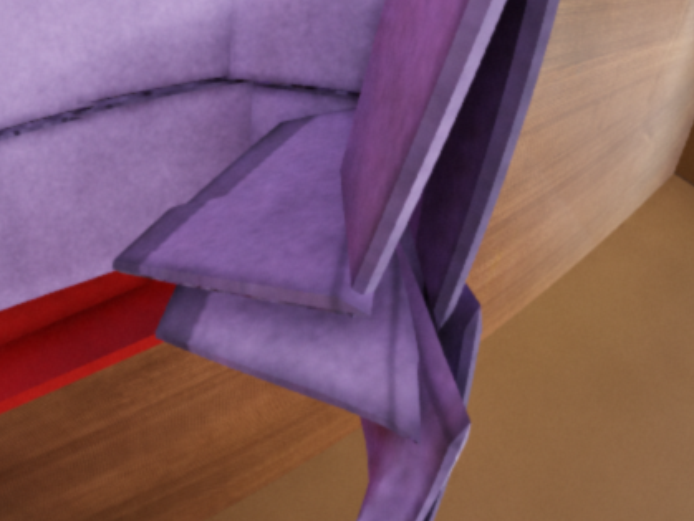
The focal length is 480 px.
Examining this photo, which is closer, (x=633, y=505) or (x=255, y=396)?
(x=255, y=396)

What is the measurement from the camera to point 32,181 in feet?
0.504

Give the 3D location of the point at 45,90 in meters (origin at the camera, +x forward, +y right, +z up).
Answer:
(0.138, -0.107, 0.061)

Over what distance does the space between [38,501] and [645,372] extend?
72.7 cm

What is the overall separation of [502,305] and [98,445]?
49.8cm

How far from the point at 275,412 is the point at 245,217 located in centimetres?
31.8

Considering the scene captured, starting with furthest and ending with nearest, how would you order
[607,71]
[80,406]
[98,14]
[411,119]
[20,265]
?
[607,71]
[80,406]
[20,265]
[98,14]
[411,119]

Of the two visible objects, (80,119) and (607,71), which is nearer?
(80,119)

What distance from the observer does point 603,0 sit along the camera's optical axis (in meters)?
0.348

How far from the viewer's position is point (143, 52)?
154mm

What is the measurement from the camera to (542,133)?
40.6cm

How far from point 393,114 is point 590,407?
0.607m

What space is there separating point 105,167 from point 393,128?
0.474 feet

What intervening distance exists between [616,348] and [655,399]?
0.321 ft

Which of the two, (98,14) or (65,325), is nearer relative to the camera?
(98,14)

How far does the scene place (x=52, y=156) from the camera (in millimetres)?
154

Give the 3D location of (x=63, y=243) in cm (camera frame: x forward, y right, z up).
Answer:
(17.8, -12.1, 0.7)

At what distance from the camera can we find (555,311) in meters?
0.665

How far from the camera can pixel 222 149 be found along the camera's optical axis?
0.203m

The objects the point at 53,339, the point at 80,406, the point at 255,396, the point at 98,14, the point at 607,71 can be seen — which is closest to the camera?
the point at 98,14

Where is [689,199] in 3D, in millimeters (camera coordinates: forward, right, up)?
(873, 774, 133)

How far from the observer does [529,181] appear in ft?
1.452

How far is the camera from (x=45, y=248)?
0.173m
